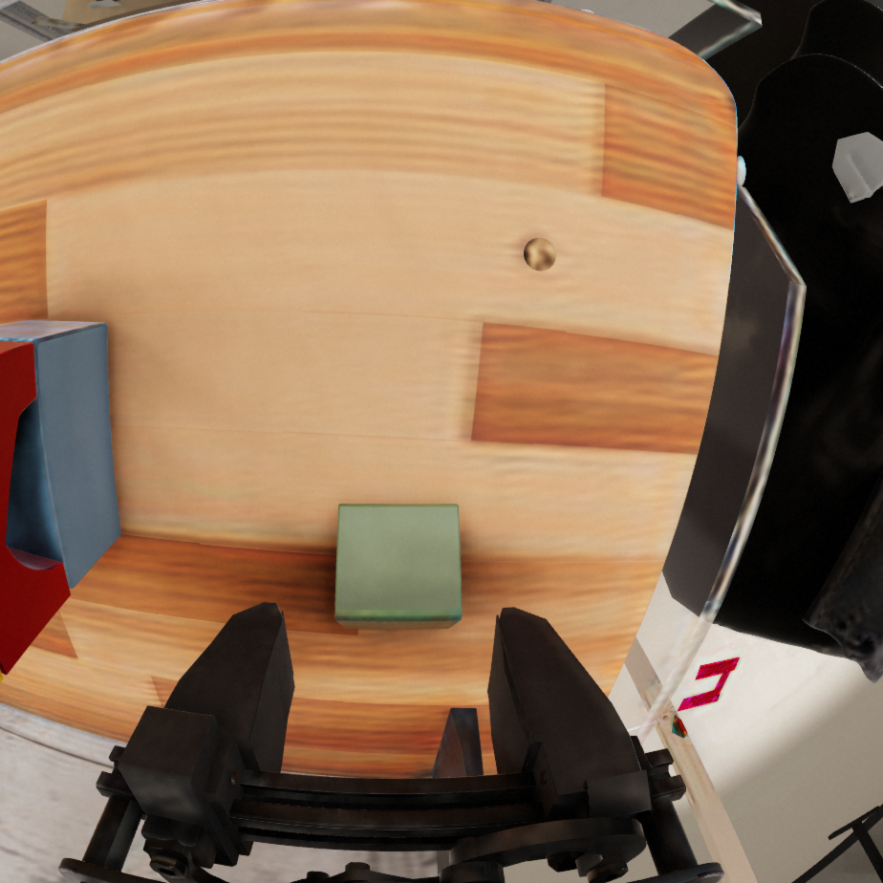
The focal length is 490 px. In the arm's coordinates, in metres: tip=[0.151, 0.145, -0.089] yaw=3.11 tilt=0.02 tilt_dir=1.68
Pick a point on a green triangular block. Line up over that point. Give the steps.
Green triangular block: at (391, 564)
Going straight down, the gripper lands at: (391, 623)
Offset right in the image ≈ 0.001 m
Offset up in the image ≈ 0.013 m
Image right, in the arm's axes = (cos(yaw), sin(yaw)) = (cos(3.11), sin(3.11)) = (-1.000, 0.032)
Image up, in the arm's axes = (-sin(yaw), cos(yaw)) = (-0.032, -1.000)
Move = offset right × image right + offset up × image up = 0.001 × (-1.000, 0.032) + 0.013 × (-0.032, -1.000) = (-0.001, -0.013) m
Goal = tip + move = (0.151, 0.145) + (-0.001, -0.013) = (0.150, 0.132) m
Length of the move = √((-0.001)² + (-0.013)²) = 0.013 m
Lined up to begin with (within 0.02 m)? 0.013 < 0.02, so yes
